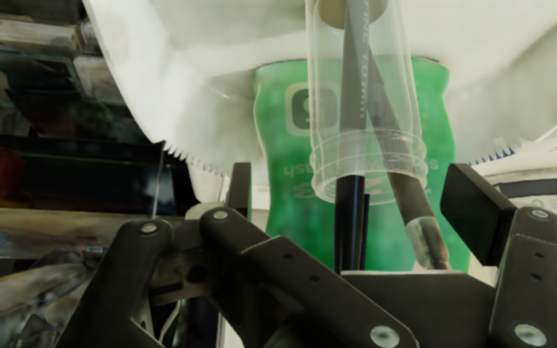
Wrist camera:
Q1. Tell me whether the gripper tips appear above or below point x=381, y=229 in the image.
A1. above

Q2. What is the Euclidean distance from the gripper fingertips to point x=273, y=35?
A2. 10.2 centimeters

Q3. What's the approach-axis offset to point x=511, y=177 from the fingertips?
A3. 20.7 centimeters

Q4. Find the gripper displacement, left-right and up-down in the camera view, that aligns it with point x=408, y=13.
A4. right by 4.4 centimeters; up by 5.6 centimeters

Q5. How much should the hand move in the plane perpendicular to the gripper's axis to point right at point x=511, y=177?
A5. right by 21.2 centimeters; down by 10.5 centimeters

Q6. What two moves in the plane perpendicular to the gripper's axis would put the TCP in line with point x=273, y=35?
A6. left by 2.6 centimeters; up by 4.4 centimeters

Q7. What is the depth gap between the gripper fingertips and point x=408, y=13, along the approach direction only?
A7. 7.5 centimeters

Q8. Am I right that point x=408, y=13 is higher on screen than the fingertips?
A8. yes

